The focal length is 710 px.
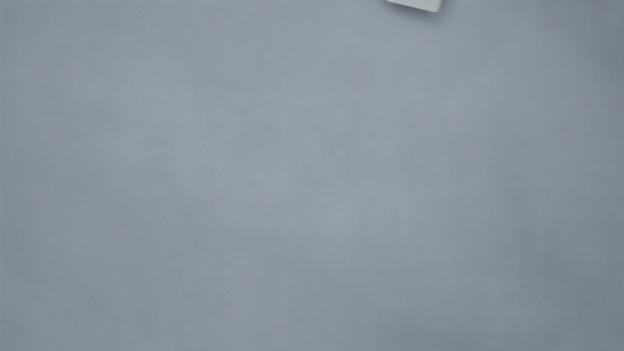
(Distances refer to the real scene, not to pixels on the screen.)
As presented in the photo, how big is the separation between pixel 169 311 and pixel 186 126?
91 millimetres

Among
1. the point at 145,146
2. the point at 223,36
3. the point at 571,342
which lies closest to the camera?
the point at 223,36

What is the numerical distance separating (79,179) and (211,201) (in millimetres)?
56

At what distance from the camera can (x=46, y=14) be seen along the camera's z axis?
0.267 meters

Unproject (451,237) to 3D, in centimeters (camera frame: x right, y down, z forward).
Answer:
(5.9, 2.6, 30.0)

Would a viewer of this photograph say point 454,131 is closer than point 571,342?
Yes

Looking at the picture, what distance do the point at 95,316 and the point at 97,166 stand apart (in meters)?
0.076

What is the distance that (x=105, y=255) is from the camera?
0.312 metres

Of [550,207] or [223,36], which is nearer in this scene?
[223,36]

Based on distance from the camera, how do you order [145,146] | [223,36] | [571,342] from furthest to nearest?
[571,342], [145,146], [223,36]

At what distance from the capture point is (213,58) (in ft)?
0.891

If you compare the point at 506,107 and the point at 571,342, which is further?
the point at 571,342

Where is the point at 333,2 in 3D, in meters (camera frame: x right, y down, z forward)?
(0.008, -0.063, 0.261)

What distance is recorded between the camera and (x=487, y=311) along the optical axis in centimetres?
31.4

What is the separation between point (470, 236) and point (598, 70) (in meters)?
0.083

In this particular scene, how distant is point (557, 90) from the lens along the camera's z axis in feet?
0.886

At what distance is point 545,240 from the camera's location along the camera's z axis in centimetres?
29.8

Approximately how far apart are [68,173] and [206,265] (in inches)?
2.76

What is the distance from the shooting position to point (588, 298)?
0.309 m

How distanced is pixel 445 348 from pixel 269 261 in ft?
0.299

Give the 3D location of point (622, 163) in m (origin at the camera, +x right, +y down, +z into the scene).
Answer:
(0.123, -0.005, 0.281)

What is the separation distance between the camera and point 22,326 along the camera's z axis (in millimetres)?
330

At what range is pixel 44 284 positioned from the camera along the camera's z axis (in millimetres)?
319
